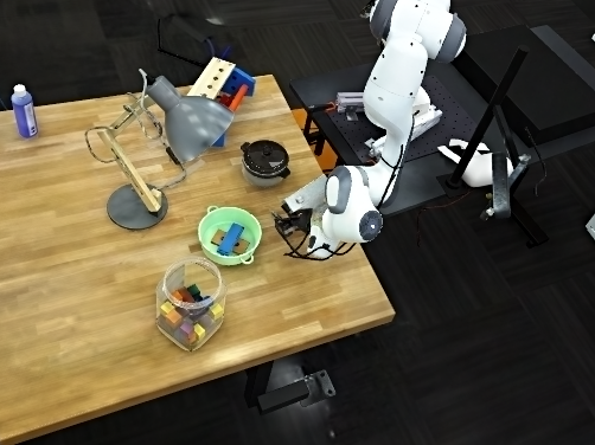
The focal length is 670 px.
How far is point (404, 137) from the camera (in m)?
1.526
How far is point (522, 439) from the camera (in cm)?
232.7
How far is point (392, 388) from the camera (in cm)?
235.3
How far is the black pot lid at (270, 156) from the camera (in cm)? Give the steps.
Actual size ≈ 12.4 cm
Edge pixels: (243, 156), (288, 156)
Apparent size = 288 - 243 = 45 px
Depth = focal length * actual size / apparent size = 670 * 12.4 / 45 = 184.6 cm
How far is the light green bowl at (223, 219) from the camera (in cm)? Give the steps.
Actual size ≈ 15.4 cm
Edge pixels: (198, 234), (260, 238)
Apparent size = sqrt((260 - 198)^2 + (238 - 234)^2) = 62 px
Depth = focal length * actual size / apparent size = 670 * 15.4 / 62 = 166.4 cm
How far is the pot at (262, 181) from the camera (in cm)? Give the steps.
Actual size ≈ 10.8 cm
Edge pixels: (243, 170), (281, 179)
Apparent size = sqrt((281 - 243)^2 + (179 - 170)^2) = 39 px
Depth = focal length * actual size / apparent size = 670 * 10.8 / 39 = 185.5 cm
